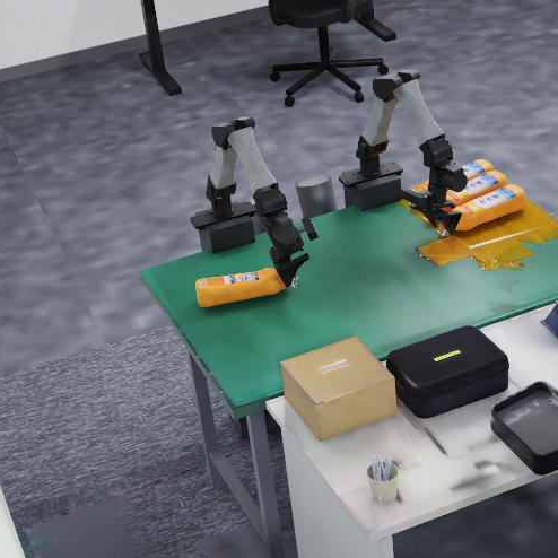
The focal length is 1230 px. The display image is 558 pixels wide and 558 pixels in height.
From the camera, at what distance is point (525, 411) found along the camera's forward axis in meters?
2.938

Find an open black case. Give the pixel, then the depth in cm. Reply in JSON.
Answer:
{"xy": [545, 410], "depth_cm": 293.4}

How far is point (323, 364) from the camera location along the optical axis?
10.013ft

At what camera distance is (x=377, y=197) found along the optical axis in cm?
390.1

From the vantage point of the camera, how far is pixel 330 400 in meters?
2.926

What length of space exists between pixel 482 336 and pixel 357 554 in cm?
63.9

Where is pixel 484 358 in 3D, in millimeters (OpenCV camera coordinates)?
(504, 196, 3034)

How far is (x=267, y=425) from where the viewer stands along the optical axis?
417.4cm

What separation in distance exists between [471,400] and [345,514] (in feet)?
1.407

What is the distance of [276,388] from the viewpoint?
3.162 meters

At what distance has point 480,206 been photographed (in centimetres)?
371.2

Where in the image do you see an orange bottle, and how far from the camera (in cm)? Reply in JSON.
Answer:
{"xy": [216, 285], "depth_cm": 349.6}

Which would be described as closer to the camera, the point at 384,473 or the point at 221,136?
the point at 384,473

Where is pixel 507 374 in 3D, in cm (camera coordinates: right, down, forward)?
(56.5, 23.6, 304.9)

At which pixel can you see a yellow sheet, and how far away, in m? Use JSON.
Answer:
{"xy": [524, 223], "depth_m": 3.730}

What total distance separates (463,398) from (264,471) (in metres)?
0.642

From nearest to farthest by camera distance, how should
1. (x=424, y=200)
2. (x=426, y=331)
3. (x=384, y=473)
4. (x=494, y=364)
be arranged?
1. (x=384, y=473)
2. (x=494, y=364)
3. (x=426, y=331)
4. (x=424, y=200)

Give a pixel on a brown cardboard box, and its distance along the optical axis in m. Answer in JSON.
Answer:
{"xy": [311, 378], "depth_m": 3.005}

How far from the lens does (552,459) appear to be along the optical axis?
9.101ft

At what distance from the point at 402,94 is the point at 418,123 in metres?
0.097
